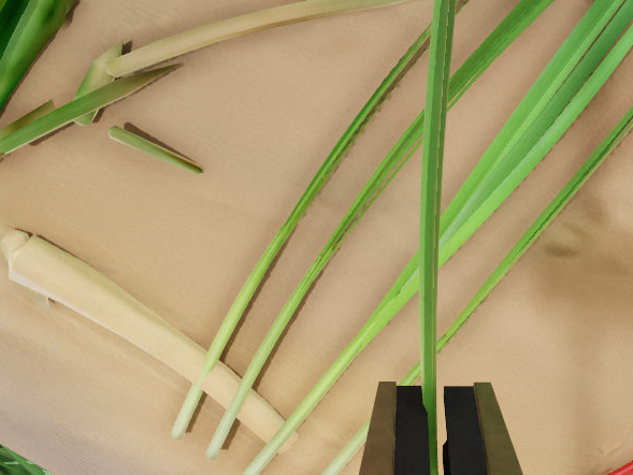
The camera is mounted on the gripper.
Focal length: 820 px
[request] lateral delta fingertips to the long green plant at [522, 154]
Answer in a sentence.
[reply] To be in line with the long green plant at [522, 154], the fingertips should slide 0.034 m right.
[request] remaining end effector advance to the long green plant at [522, 154]? Answer in a sentence.
[reply] Counting only the direction the gripper points, the long green plant at [522, 154] is ahead of the jaw tips by 0.108 m.
[request] Looking at the wrist camera feed, what's the up/down separation between the long green plant at [522, 154] and the gripper's pointing line? Answer in a sentence.
[reply] To line the gripper up with the long green plant at [522, 154] in its own frame, it must move 0.047 m up.
